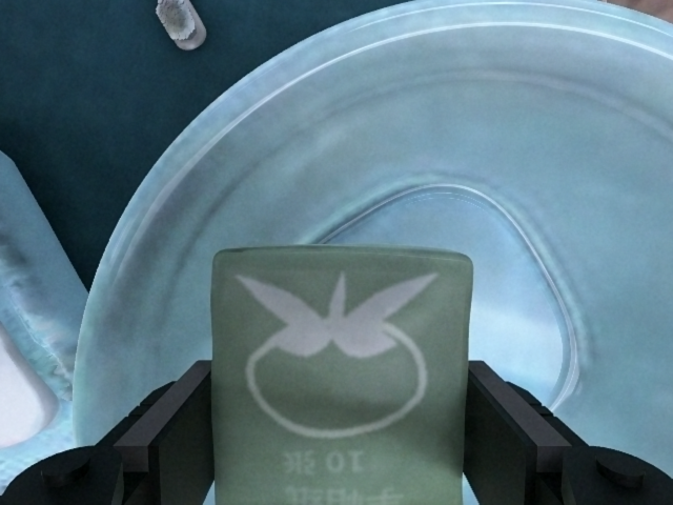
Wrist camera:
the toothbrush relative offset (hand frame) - Left 0.08 meters, then up 0.14 meters, then forward 0.11 meters.
